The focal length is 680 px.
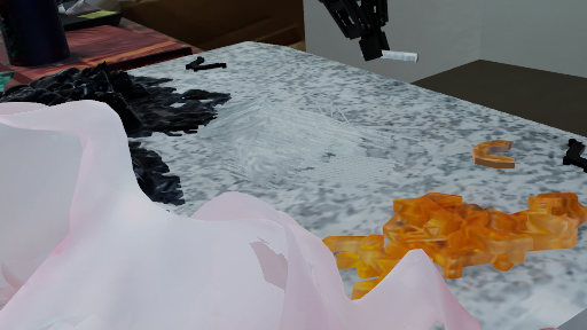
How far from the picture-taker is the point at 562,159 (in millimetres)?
466

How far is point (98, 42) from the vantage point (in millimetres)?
1014

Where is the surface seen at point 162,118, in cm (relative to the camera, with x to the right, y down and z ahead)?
(-11.8, -4.2, 61.0)

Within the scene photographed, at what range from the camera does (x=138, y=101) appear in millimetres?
662

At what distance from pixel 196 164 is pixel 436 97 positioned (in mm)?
228

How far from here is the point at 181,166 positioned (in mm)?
511

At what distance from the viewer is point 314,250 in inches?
7.22

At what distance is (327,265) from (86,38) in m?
0.956

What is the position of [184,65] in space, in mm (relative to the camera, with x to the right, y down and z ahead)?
(-126, -114, 777)

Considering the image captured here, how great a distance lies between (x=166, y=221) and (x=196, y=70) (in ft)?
1.944

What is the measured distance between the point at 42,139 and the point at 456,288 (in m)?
0.219

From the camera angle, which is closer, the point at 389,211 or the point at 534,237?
the point at 534,237

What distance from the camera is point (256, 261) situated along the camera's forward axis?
0.168 metres

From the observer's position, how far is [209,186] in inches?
18.73

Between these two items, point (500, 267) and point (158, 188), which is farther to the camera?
point (158, 188)

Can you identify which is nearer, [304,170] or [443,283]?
[443,283]

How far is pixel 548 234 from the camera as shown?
0.371 metres
